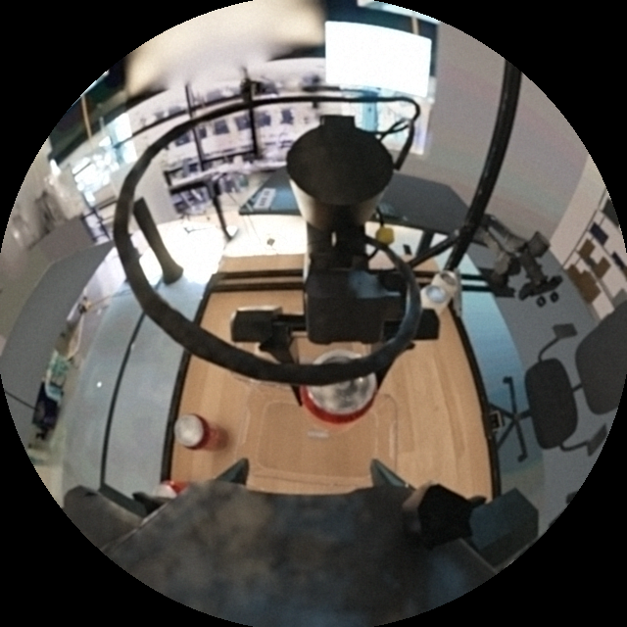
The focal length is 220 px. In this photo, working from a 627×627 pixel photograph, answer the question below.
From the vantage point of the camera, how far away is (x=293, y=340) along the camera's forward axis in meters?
0.205

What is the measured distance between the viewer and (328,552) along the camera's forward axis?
1.3 centimetres

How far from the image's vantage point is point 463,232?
16.65 inches

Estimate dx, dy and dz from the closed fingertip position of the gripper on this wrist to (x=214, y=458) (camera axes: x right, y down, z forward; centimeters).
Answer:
(-20.2, 19.8, 23.4)

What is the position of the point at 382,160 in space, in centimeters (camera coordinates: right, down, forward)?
(3.6, -7.9, 9.1)

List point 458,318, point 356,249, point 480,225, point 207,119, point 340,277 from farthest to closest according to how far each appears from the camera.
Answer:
point 480,225
point 458,318
point 356,249
point 340,277
point 207,119

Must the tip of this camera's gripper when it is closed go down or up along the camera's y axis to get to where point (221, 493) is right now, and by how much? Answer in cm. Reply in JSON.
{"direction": "up", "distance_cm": 7.1}

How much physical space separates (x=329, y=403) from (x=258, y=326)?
8.3 cm

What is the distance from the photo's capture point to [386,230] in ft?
0.400

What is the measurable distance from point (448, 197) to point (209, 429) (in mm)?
1546

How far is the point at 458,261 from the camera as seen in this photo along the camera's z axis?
1.689 ft

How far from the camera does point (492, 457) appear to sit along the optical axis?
0.301 meters

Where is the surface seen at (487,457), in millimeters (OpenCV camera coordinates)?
(401, 331, 315)

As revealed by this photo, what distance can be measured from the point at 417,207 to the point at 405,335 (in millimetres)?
1105

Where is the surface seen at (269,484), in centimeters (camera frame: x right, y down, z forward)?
(-8.4, 32.8, 32.7)

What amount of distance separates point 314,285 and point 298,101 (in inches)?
4.51

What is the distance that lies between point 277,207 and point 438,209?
80.5 centimetres

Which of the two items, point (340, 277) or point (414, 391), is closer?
point (340, 277)

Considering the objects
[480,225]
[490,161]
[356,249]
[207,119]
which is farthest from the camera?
[480,225]

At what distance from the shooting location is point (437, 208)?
0.925m

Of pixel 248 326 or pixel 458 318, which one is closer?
pixel 248 326

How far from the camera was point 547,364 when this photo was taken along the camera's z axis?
67.5 centimetres

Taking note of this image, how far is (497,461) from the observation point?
0.950 ft

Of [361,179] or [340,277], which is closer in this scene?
[361,179]

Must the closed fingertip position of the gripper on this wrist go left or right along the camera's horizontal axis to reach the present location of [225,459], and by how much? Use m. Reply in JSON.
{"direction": "left", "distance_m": 0.175}

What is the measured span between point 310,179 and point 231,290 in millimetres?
574

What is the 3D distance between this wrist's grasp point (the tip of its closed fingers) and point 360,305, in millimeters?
108
